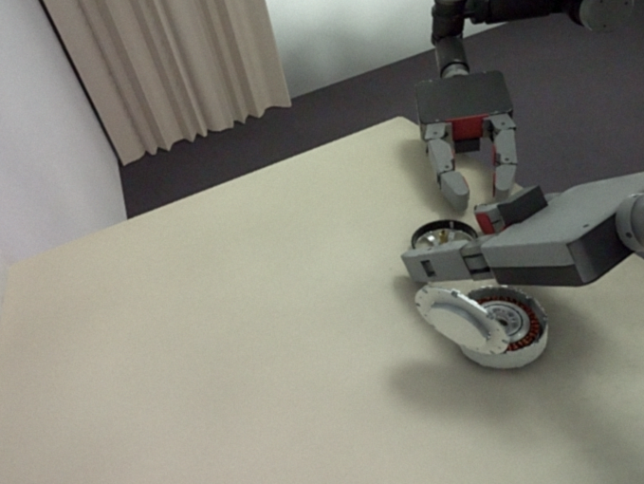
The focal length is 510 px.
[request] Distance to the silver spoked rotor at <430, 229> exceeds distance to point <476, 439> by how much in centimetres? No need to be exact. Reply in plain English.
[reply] Estimated 24 cm.
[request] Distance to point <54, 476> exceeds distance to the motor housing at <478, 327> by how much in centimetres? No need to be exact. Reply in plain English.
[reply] Estimated 7 cm.
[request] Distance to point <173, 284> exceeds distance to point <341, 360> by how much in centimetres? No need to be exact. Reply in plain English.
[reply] Estimated 17 cm.
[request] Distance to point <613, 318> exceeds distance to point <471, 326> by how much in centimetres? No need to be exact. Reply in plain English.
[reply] Estimated 8 cm.
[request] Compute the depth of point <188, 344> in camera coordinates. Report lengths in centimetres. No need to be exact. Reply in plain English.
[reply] Point <188, 344> sits about 64 cm away.
